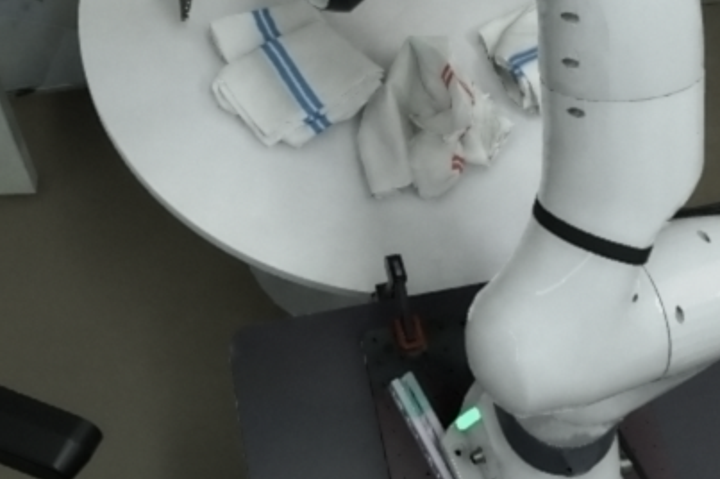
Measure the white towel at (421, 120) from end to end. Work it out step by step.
Real size ≈ 19.3 cm
Edges: (364, 164), (473, 82)
Size in the image = √((473 − 364)² + (164 − 82)²) = 136 px
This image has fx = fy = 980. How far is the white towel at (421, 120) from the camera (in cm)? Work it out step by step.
Distance = focal length × real size ÷ size in the image = 980 × 19.3 ÷ 136 = 139.1 cm
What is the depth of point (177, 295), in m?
1.936
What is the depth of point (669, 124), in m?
0.628
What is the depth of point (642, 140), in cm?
62.7
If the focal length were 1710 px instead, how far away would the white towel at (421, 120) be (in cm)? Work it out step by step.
Distance = focal length × real size ÷ size in the image = 1710 × 19.3 ÷ 136 = 242.7 cm
